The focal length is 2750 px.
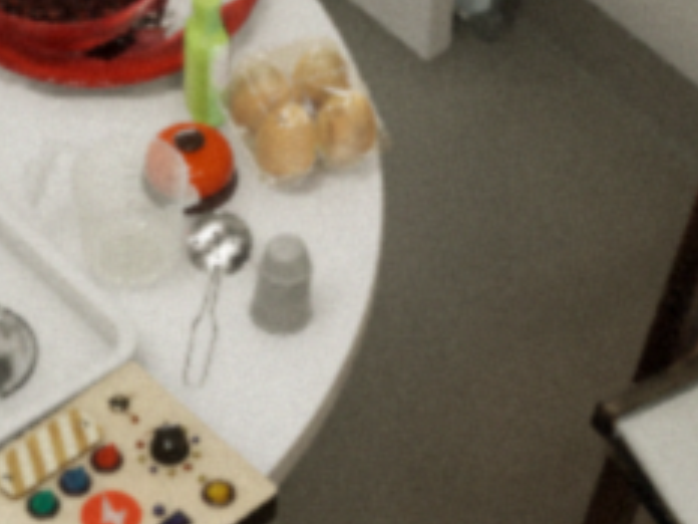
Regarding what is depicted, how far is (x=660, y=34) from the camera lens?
301.6 centimetres

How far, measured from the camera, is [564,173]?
305.7 cm

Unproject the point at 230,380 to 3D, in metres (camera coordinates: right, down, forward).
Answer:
(-0.082, 0.082, 1.908)

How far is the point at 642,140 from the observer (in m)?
3.094

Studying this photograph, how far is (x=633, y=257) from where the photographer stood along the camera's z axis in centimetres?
298.0

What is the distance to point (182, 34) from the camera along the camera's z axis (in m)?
2.112

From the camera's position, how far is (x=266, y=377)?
6.269 ft

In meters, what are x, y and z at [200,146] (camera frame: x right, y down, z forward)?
(-0.108, -0.084, 1.992)

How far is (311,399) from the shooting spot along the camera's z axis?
190.0cm

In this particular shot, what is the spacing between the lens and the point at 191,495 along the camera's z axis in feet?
5.929
